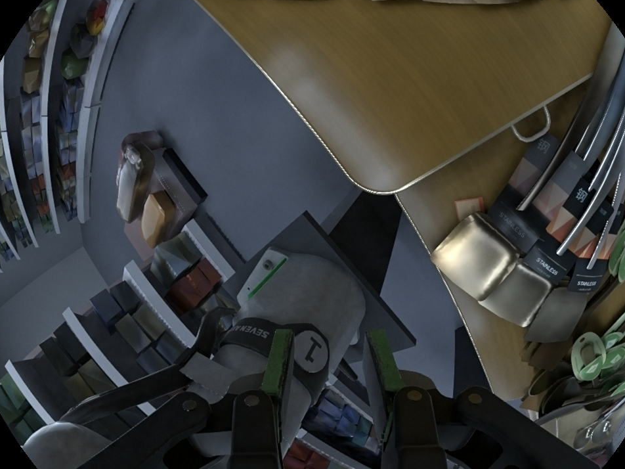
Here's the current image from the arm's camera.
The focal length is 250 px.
What's the range from the camera to pixel (x=352, y=439)? Answer in cm. Leave out the unit.
119.1
please estimate depth for pixel (x=238, y=150)
Answer in cm. Leave out the unit.
100.1
What distance is pixel (x=419, y=311) from the camera at? Answer in cm. Leave out the unit.
99.3
I'd like the distance from the camera to pixel (x=562, y=161). Answer in cm. Leave out the unit.
14.8
